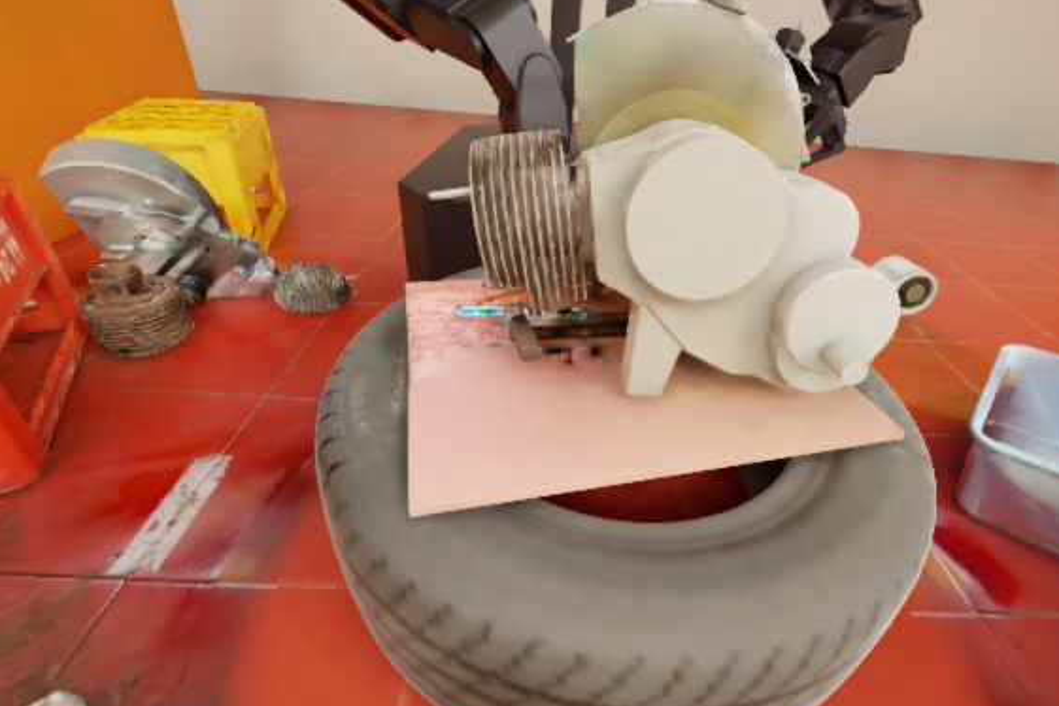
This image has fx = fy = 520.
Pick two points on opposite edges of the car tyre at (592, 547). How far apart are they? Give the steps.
Physical size ≈ 42.6 cm
Endpoints: (322, 508), (907, 594)
Apparent size = √((907 − 322)² + (594 − 508)²) = 591 px
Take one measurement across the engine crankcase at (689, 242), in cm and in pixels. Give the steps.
Physical size ≈ 31.9 cm
Endpoints: (574, 76), (791, 388)
Apparent size = √((791 − 574)² + (388 − 76)²) = 380 px
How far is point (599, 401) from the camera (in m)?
0.48
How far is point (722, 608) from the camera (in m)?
0.33
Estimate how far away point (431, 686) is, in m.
0.40
